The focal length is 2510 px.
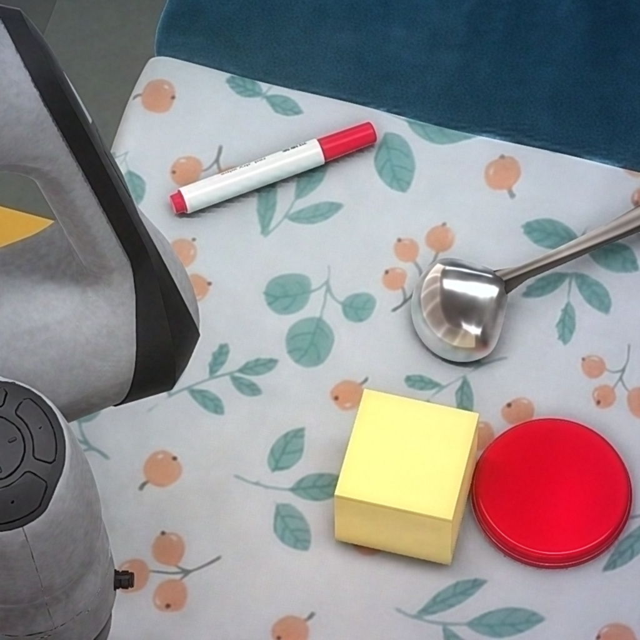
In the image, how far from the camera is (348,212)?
162.6 centimetres

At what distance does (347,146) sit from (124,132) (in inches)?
5.92

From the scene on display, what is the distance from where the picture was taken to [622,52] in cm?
168.0

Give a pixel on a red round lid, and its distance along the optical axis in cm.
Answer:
(566, 472), 152.0 cm

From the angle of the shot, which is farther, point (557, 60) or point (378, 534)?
point (557, 60)

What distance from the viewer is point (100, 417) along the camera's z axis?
1.557m

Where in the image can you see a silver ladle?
[470, 295]

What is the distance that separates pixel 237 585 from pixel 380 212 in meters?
0.273

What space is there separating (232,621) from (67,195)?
410 millimetres

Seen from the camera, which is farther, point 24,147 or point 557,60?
point 557,60

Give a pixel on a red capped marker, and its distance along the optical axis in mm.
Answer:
(297,164), 1626 mm

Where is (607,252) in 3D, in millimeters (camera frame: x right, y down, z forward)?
(184, -43, 1606)

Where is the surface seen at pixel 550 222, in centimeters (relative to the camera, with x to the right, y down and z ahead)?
(14.8, -6.3, 161.7)

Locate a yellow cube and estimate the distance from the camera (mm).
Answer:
[400,437], 1472 mm

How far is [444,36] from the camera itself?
5.542 ft

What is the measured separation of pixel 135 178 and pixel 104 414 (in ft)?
0.567

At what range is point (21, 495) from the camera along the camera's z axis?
115.9cm

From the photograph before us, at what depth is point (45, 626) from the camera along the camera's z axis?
1253 mm

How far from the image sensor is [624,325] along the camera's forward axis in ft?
5.188

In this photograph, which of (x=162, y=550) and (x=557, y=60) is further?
(x=557, y=60)

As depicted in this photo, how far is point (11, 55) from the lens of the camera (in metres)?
1.106
